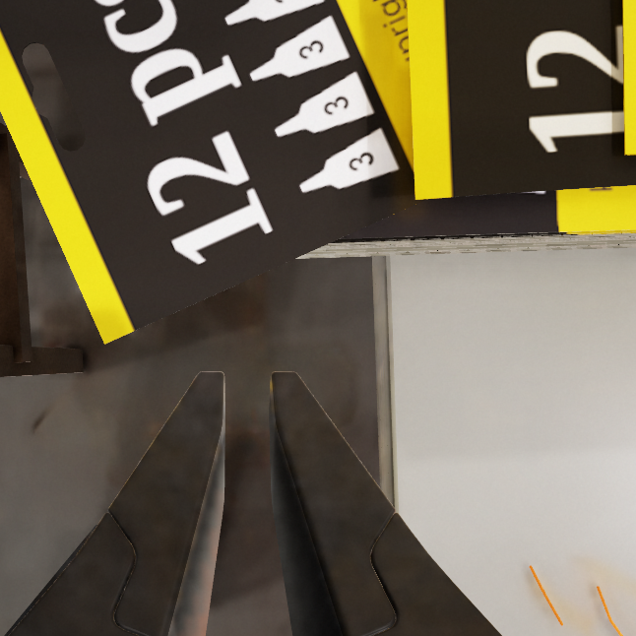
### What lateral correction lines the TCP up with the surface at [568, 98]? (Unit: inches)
2.6 inches to the right

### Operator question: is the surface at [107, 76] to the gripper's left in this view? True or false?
true

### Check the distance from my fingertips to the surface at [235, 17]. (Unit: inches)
3.7 inches

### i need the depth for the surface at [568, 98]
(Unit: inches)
5.6 inches

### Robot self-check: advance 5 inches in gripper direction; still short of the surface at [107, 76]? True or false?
false

